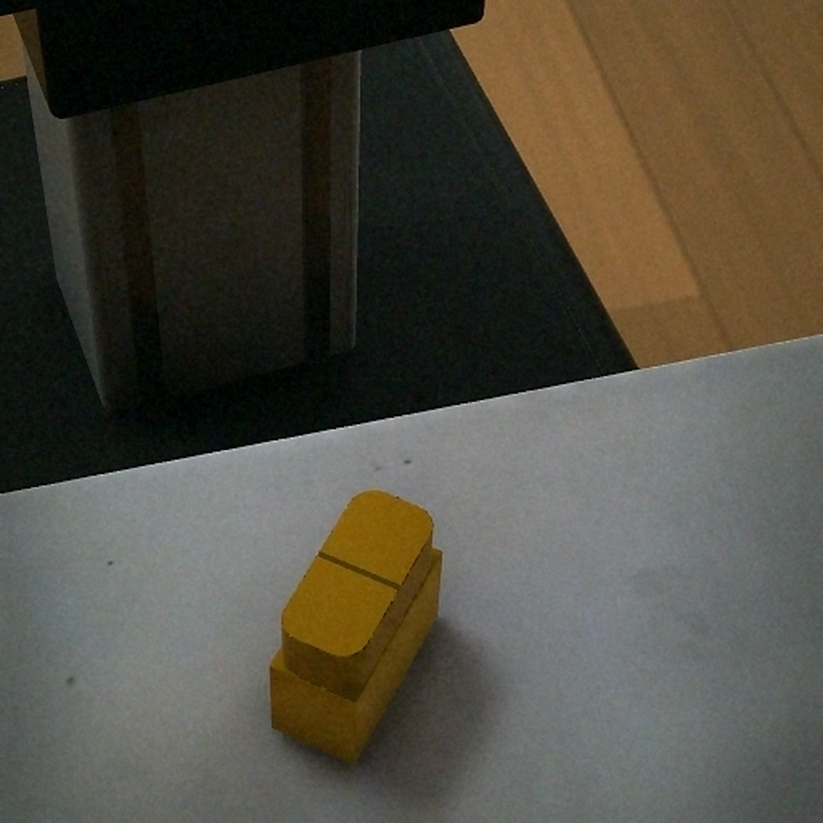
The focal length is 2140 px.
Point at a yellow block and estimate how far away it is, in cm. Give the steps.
Location: (351, 614)
Edge pixels: (291, 736), (420, 506)
Size in the image = √((420 − 291)² + (736 − 506)²) = 264 px
Real size ≈ 8.3 cm
Depth = focal length × real size ÷ size in the image = 2140 × 8.3 ÷ 264 = 67.3 cm
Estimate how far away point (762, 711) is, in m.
0.681
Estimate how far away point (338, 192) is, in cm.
127.7
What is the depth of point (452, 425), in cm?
74.7
